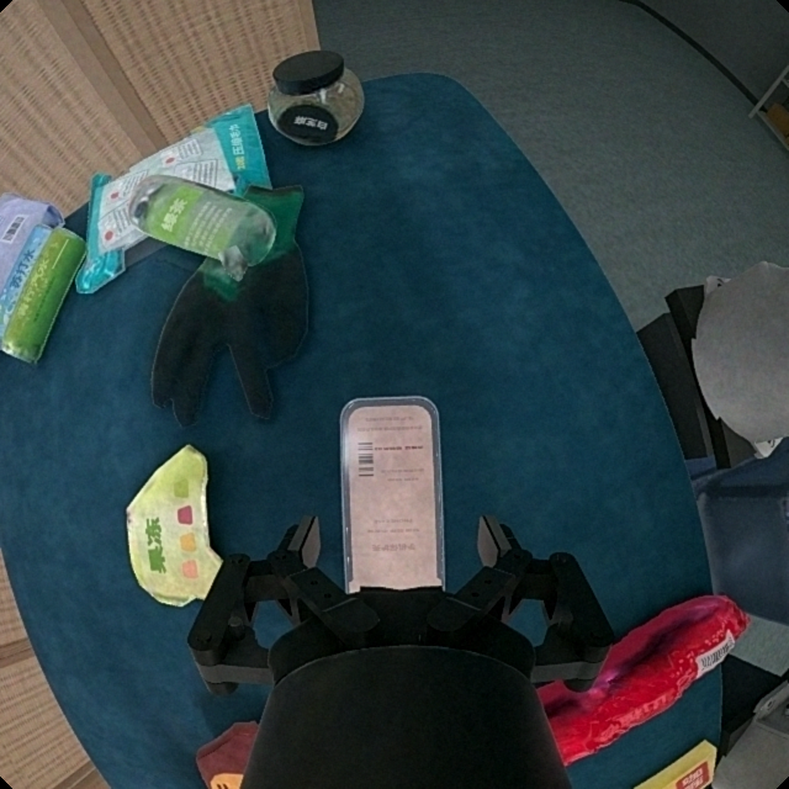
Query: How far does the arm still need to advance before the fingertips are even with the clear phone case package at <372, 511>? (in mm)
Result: 48 millimeters
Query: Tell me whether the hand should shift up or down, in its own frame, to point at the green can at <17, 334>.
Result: up
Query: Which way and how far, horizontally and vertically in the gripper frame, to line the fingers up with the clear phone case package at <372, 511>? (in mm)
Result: 17 millimeters left; 14 millimeters down
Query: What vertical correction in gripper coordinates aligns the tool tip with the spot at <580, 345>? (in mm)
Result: 97 millimeters up
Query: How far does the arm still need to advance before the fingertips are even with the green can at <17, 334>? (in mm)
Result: 70 millimeters
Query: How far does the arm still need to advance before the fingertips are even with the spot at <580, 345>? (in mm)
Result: 99 millimeters
